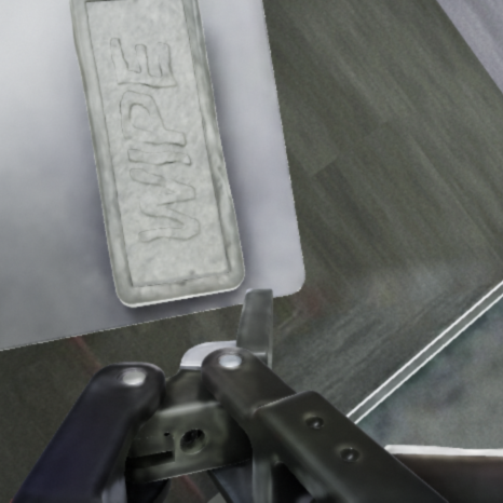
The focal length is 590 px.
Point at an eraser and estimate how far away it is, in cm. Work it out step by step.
Location: (184, 177)
Edge pixels: (93, 150), (217, 128)
Span in the image = sqrt((217 - 93)^2 + (150 - 128)^2) = 126 px
True span: about 4.8 cm
Distance from the camera = focal length * true span / span in the image = 590 * 4.8 / 126 = 22.5 cm
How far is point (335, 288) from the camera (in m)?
1.271
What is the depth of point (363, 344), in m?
1.273
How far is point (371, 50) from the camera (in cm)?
132.7
